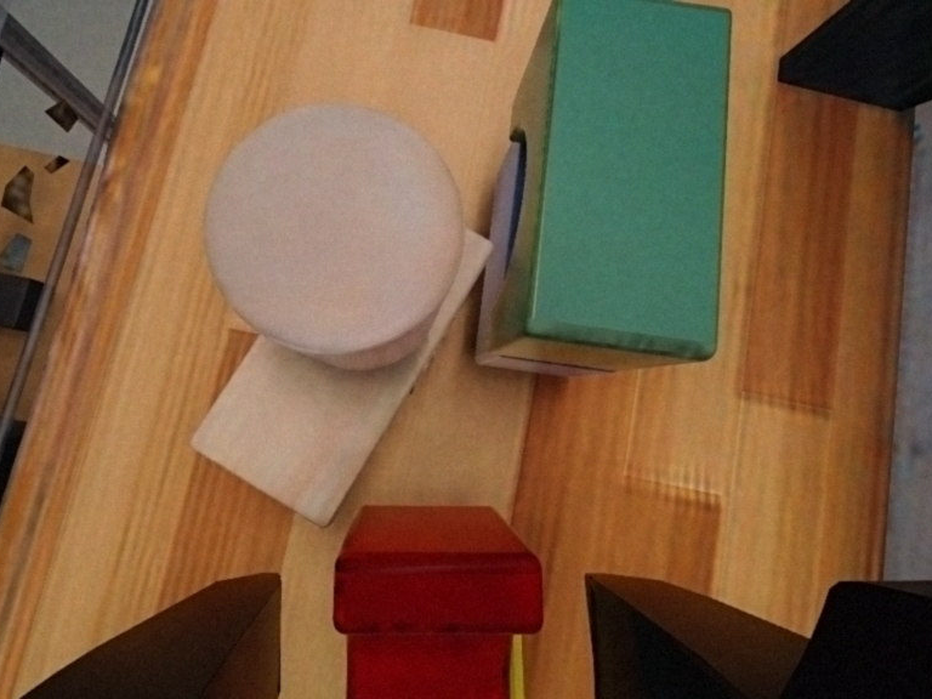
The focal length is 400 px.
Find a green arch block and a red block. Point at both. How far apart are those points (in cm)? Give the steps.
Green arch block: at (644, 194), depth ≈ 6.3 cm
Red block: at (454, 615), depth ≈ 5.5 cm
Offset across the image ≈ 6.8 cm
Depth offset = 6.3 − 5.5 = 0.8 cm
Distance = √(offset across the image² + depth offset²) = √(6.8² + 0.8²) = 6.8 cm
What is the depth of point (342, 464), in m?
0.070
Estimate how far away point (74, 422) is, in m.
0.113
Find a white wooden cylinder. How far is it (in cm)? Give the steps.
Location: (373, 261)
Edge pixels: (217, 173), (451, 285)
Size in the image = √((451 − 217)² + (285 − 173)²) = 259 px
Real size ≈ 2.8 cm
Depth = focal length × real size ÷ size in the image = 400 × 2.8 ÷ 259 = 4.3 cm
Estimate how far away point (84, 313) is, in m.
0.116
